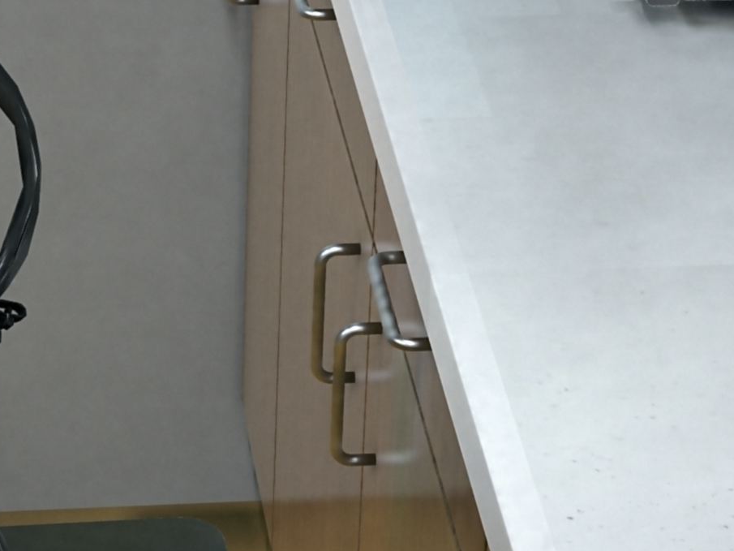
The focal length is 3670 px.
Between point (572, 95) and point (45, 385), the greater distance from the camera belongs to point (45, 385).
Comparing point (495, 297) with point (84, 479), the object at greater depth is point (84, 479).
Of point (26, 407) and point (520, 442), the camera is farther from point (26, 407).
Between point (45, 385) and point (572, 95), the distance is 4 ft.
